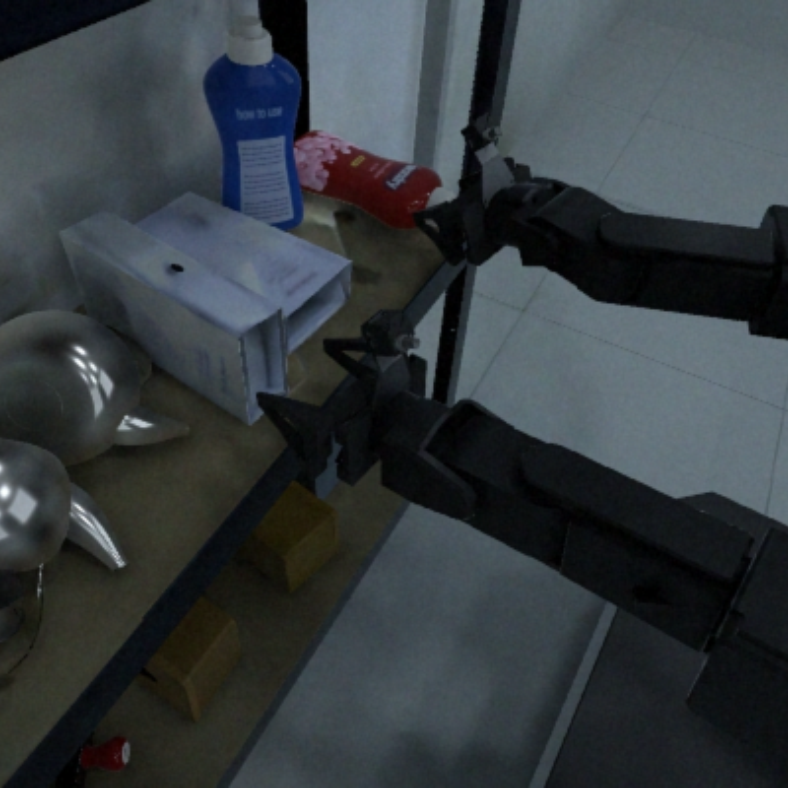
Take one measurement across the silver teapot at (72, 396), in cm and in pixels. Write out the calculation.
True size ~ 12.0 cm
Opposite edges: (49, 309), (89, 458)
Size in pixels = sqrt((89 - 49)**2 + (458 - 309)**2) = 154 px
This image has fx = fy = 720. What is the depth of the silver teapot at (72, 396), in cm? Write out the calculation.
Depth = focal length * true size / size in pixels = 720 * 12.0 / 154 = 56.1 cm
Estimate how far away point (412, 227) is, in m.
0.86
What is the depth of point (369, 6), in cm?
115.3
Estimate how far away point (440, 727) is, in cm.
103.1
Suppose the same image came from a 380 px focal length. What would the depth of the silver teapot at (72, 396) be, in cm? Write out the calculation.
Depth = focal length * true size / size in pixels = 380 * 12.0 / 154 = 29.6 cm
